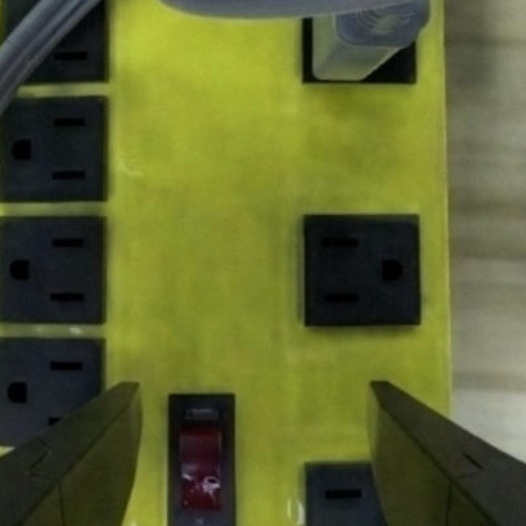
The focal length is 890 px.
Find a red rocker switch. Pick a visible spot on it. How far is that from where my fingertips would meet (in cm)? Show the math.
Where the fingertips would meet: pixel (254, 396), depth ≈ 18.0 cm
Red rocker switch: pixel (206, 450), depth ≈ 20.0 cm
Forward = object depth - fingertip depth = 20.0 - 18.0 = 2.0 cm
Right of the fingertips ≈ -1.1 cm
Down from the fingertips ≈ 1.7 cm
Total distance = sqrt(forward^2 + right^2 + down^2) = sqrt(2.0^2 + (-1.1)^2 + 1.7^2) = 2.8 cm
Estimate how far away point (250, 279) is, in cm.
20.6
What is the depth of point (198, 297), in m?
0.206
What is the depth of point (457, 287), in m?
0.244
